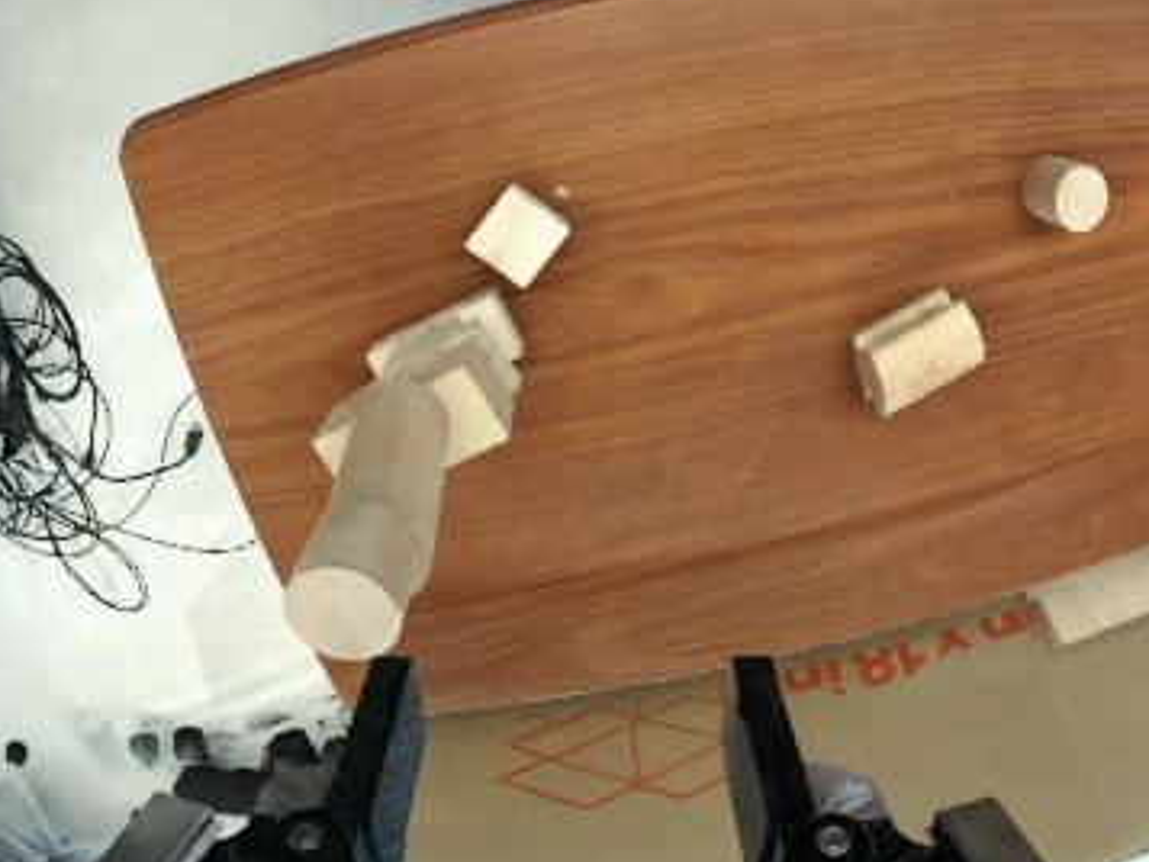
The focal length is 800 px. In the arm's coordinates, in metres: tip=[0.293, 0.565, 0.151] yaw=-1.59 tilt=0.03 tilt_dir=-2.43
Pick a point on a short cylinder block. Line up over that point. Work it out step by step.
Short cylinder block: pixel (1073, 197)
Spot straight below the gripper: (572, 320)
Error right in the picture ≈ 0.208 m
Error up in the picture ≈ 0.065 m
Picture right, in the arm's axes = (cos(yaw), sin(yaw)) = (cos(-1.59), sin(-1.59)) = (-0.019, -1.000)
Picture up, in the arm's axes = (-sin(yaw), cos(yaw)) = (1.000, -0.019)
Move = error right × picture right + error up × picture up = 0.208 × (-0.019, -1.000) + 0.065 × (1.000, -0.019) = (0.061, -0.209) m
New position = tip + move = (0.293, 0.565) + (0.061, -0.209) = (0.354, 0.356) m
Distance to move = √(0.061² + (-0.209)²) = 0.218 m
Lined up before the move (within 0.02 m)? 0.218 ≥ 0.02, so no
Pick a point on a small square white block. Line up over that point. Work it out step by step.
Small square white block: pixel (523, 223)
Spot straight below the gripper: (572, 320)
Error right in the picture ≈ -0.019 m
Error up in the picture ≈ 0.045 m
Picture right, in the arm's axes = (cos(yaw), sin(yaw)) = (cos(-1.59), sin(-1.59)) = (-0.019, -1.000)
Picture up, in the arm's axes = (-sin(yaw), cos(yaw)) = (1.000, -0.019)
Move = error right × picture right + error up × picture up = -0.019 × (-0.019, -1.000) + 0.045 × (1.000, -0.019) = (0.045, 0.018) m
New position = tip + move = (0.293, 0.565) + (0.045, 0.018) = (0.338, 0.583) m
Distance to move = √(0.045² + 0.018²) = 0.048 m
Lined up before the move (within 0.02 m)? 0.048 ≥ 0.02, so no
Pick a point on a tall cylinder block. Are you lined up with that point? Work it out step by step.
Tall cylinder block: pixel (391, 439)
Spot straight below the gripper: (572, 320)
Error right in the picture ≈ -0.052 m
Error up in the picture ≈ 0.005 m, ignoring height (the point only appears below the landing spot because of the viewpoint)
Picture right, in the arm's axes = (cos(yaw), sin(yaw)) = (cos(-1.59), sin(-1.59)) = (-0.019, -1.000)
Picture up, in the arm's axes = (-sin(yaw), cos(yaw)) = (1.000, -0.019)
Move = error right × picture right + error up × picture up = -0.052 × (-0.019, -1.000) + 0.005 × (1.000, -0.019) = (0.006, 0.052) m
New position = tip + move = (0.293, 0.565) + (0.006, 0.052) = (0.299, 0.617) m
Distance to move = √(0.006² + 0.052²) = 0.052 m
Lined up (within 0.02 m)? 0.052 ≥ 0.02, so no
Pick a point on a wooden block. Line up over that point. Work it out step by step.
Wooden block: pixel (944, 339)
Spot straight below the gripper: (572, 320)
Error right in the picture ≈ 0.153 m
Error up in the picture ≈ 0.002 m
Picture right, in the arm's axes = (cos(yaw), sin(yaw)) = (cos(-1.59), sin(-1.59)) = (-0.019, -1.000)
Picture up, in the arm's axes = (-sin(yaw), cos(yaw)) = (1.000, -0.019)
Move = error right × picture right + error up × picture up = 0.153 × (-0.019, -1.000) + 0.002 × (1.000, -0.019) = (-0.001, -0.153) m
New position = tip + move = (0.293, 0.565) + (-0.001, -0.153) = (0.292, 0.412) m
Distance to move = √((-0.001)² + (-0.153)²) = 0.153 m
Lined up before the move (within 0.02 m)? 0.153 ≥ 0.02, so no
